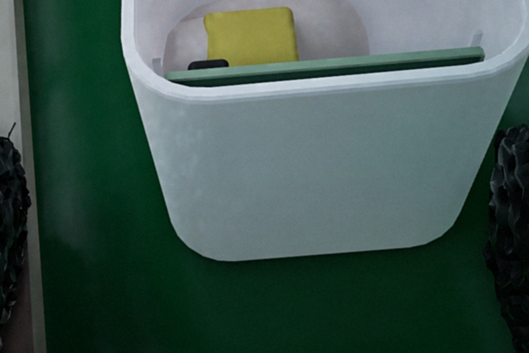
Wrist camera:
[request] 2 in forward along the gripper axis — would that still leave it short of the point at (100, 29)?
(A) No
(B) Yes
[reply] (A) No
[request] Is the point at (2, 120) at a distance of less than 1 in from the tips of the gripper fingers?
(A) No
(B) Yes
[reply] (A) No
[request] Would the gripper have to move left or right to meet the point at (100, 29)?
(A) right
(B) left
[reply] (B) left
